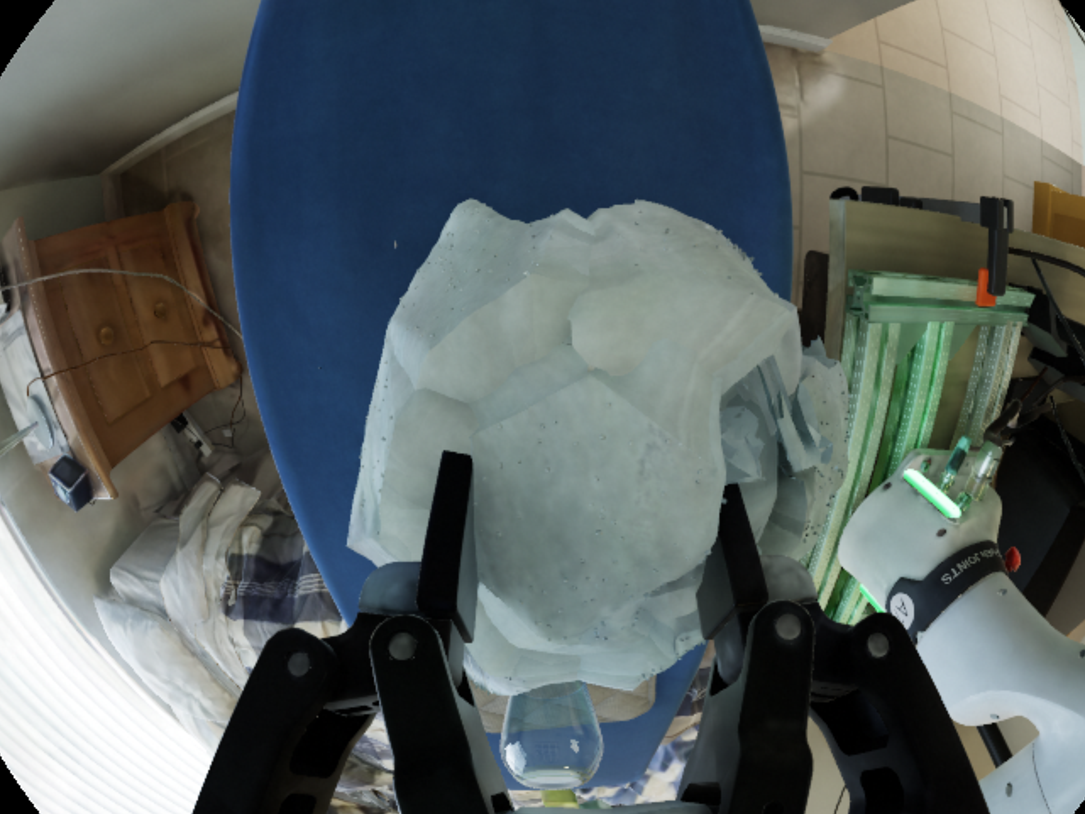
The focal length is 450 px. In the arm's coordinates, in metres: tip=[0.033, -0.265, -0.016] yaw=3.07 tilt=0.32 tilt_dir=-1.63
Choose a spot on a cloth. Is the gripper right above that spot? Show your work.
Cloth: pixel (588, 325)
Going straight down, the gripper lands at: (580, 414)
Offset right in the image ≈ -0.001 m
Offset up in the image ≈ 0.035 m
Image right, in the arm's axes = (cos(yaw), sin(yaw)) = (cos(3.07), sin(3.07)) = (-0.997, 0.072)
Image up, in the arm's axes = (-sin(yaw), cos(yaw)) = (-0.072, -0.997)
Move = offset right × image right + offset up × image up = -0.001 × (-0.997, 0.072) + 0.035 × (-0.072, -0.997) = (-0.002, -0.035) m
Target = tip + move = (0.033, -0.265) + (-0.002, -0.035) = (0.031, -0.300) m
Length of the move = √((-0.002)² + (-0.035)²) = 0.035 m
Lined up (within 0.02 m)? 0.035 ≥ 0.02, so no
